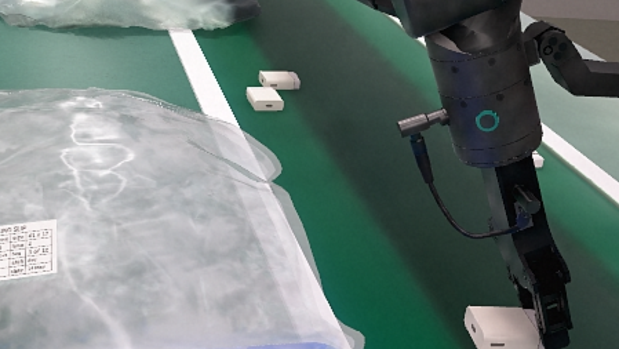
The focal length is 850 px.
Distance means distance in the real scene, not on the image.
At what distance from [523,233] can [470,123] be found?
8.8 cm

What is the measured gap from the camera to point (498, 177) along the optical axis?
1.742 ft

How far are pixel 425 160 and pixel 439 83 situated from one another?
51 mm

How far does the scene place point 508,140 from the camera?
513mm

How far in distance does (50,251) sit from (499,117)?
12.65 inches

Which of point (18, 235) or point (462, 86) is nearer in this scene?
point (462, 86)

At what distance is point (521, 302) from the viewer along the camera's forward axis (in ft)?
2.026

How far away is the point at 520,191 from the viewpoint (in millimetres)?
525

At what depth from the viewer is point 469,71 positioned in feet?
1.628

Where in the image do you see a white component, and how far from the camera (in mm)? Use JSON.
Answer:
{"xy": [492, 323], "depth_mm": 592}

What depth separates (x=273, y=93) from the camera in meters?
1.148

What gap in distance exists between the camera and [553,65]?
20.50 inches

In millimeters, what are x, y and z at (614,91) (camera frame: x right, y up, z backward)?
(189, 51, -524)

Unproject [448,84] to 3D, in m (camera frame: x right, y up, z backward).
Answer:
(0.084, 0.054, -0.509)

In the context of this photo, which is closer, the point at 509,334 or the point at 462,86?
the point at 462,86

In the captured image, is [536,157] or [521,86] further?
[536,157]

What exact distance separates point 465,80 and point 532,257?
0.131 metres

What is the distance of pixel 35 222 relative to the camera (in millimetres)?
614
